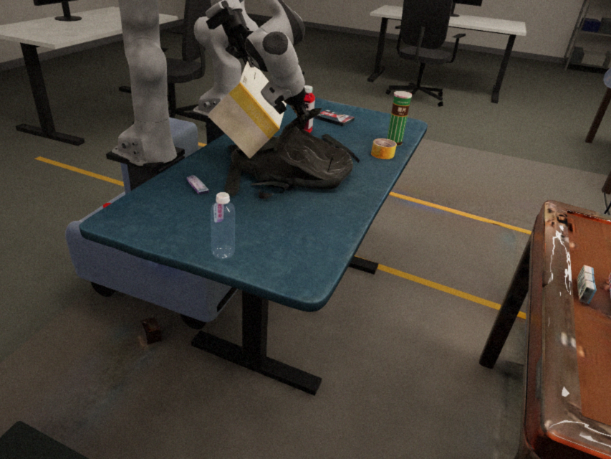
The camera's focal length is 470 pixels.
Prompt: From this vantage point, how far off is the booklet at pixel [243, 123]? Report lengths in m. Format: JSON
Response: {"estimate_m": 1.51}

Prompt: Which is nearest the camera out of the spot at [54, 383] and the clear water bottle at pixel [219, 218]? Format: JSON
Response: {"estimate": "clear water bottle at pixel [219, 218]"}

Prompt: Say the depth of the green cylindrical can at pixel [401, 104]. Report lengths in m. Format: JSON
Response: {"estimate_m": 1.79}

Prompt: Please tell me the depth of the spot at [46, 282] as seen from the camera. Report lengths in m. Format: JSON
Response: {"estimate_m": 2.20}

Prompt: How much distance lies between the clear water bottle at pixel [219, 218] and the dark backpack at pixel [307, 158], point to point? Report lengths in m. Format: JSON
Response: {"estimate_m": 0.53}

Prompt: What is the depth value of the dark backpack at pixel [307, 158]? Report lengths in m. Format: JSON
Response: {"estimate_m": 1.55}

